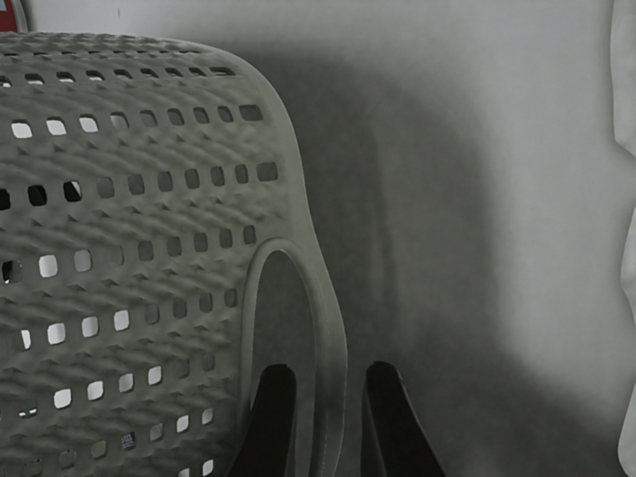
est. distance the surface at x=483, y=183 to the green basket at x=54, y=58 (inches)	3
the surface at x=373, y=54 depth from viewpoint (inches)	6
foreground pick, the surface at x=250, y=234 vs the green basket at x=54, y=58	green basket at x=54, y=58
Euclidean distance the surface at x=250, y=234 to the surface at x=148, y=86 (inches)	4
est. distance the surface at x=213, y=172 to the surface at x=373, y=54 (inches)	4
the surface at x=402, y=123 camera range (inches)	6
